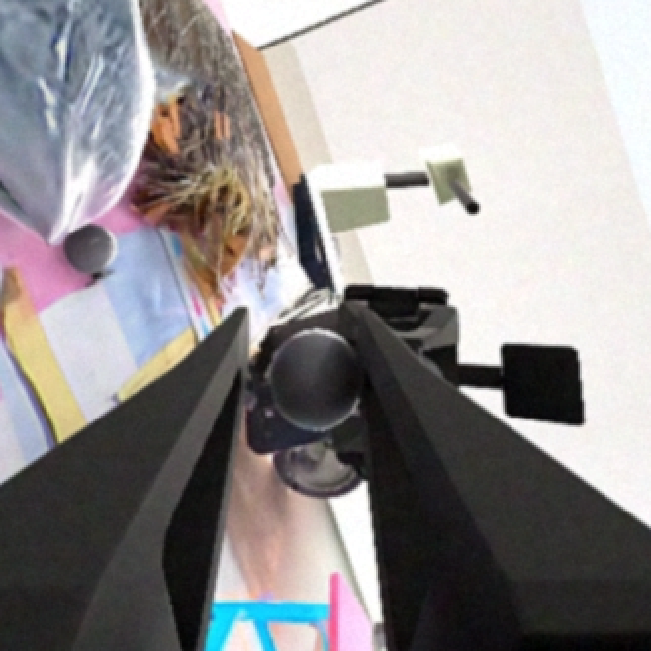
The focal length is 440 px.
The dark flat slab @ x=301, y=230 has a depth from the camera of 21.8 in.
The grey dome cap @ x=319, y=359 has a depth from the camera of 4.4 in.
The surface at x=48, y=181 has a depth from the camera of 5.0 in.
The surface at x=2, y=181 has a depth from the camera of 4.9 in.
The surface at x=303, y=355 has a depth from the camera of 4.4 in.
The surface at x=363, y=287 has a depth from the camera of 10.9 in.
